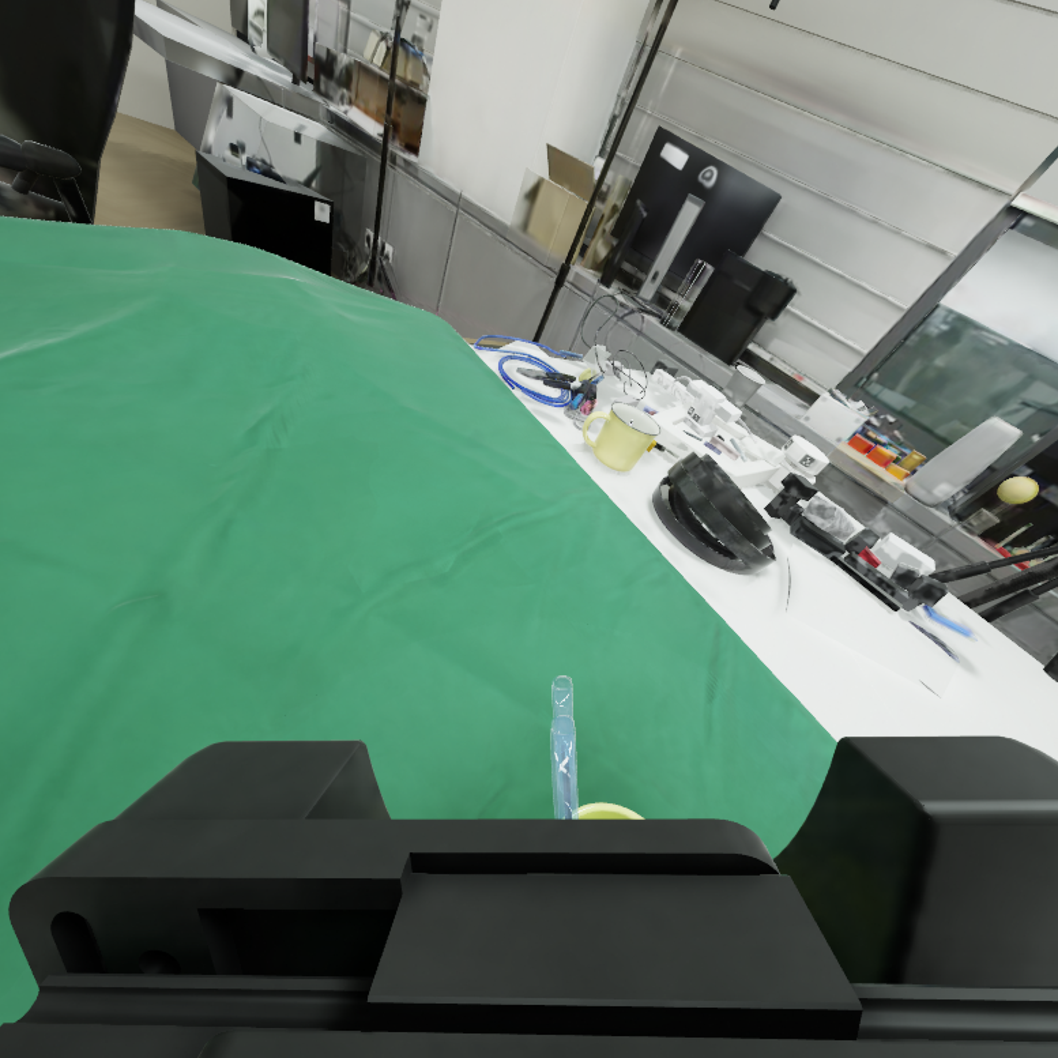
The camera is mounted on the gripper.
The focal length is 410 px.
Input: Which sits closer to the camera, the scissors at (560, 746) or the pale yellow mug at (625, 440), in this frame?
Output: scissors
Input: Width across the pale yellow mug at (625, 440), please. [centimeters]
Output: 11.0
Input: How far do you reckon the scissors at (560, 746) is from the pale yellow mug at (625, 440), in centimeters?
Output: 60.8
